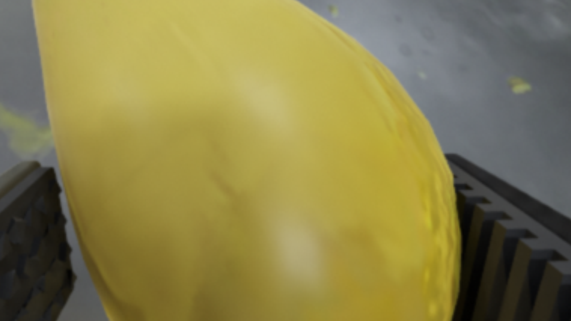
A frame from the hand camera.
| depth to the point at [516, 110] | 9 inches |
| range the point at [506, 228] to the point at [2, 300] | 2 inches |
| camera range to the point at [506, 228] | 2 inches |
